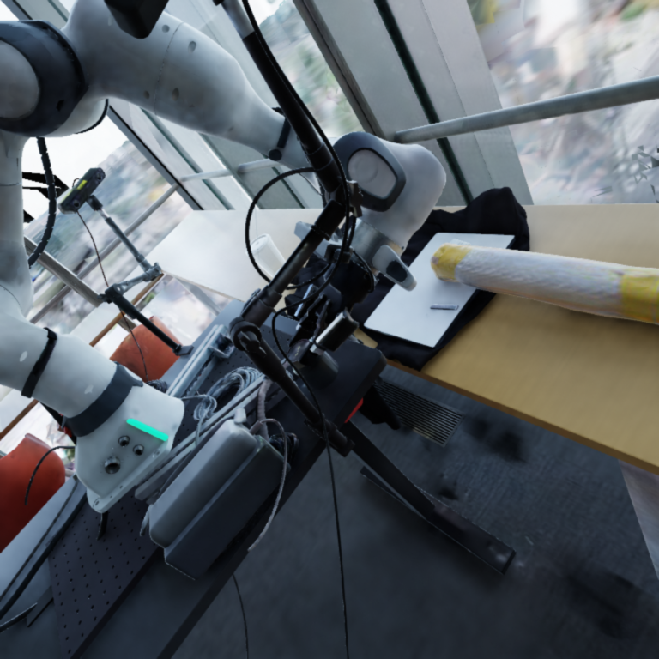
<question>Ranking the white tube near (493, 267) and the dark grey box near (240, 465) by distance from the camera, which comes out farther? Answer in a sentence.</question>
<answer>Of the white tube near (493, 267) and the dark grey box near (240, 465), the one sitting further away is the white tube.</answer>
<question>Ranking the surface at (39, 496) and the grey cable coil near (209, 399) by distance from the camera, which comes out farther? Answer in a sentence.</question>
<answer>Of the surface at (39, 496) and the grey cable coil near (209, 399), the one sitting further away is the surface at (39, 496).</answer>
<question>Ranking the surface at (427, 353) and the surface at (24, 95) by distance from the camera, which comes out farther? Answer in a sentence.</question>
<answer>Of the surface at (427, 353) and the surface at (24, 95), the one sitting further away is the surface at (427, 353).</answer>
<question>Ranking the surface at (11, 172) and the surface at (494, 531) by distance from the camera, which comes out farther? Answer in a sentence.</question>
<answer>Of the surface at (11, 172) and the surface at (494, 531), the one sitting further away is the surface at (494, 531).</answer>
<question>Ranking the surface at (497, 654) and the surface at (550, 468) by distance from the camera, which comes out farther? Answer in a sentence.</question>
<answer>Of the surface at (497, 654) and the surface at (550, 468), the one sitting further away is the surface at (550, 468).</answer>
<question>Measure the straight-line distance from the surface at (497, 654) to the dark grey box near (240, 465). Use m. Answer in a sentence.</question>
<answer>Going straight from the surface at (497, 654) to the dark grey box near (240, 465) covers 0.941 m.</answer>
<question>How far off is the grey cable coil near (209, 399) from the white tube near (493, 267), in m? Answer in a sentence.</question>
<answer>The vector from the white tube near (493, 267) to the grey cable coil near (209, 399) has a length of 0.573 m.</answer>
